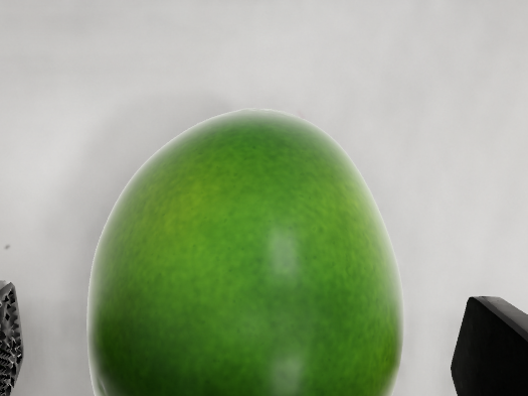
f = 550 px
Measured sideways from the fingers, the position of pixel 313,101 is 0.020 m right.
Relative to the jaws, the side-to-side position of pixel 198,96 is 0.012 m left.
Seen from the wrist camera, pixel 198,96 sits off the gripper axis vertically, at 0.037 m up.
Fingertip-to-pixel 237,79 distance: 0.072 m.
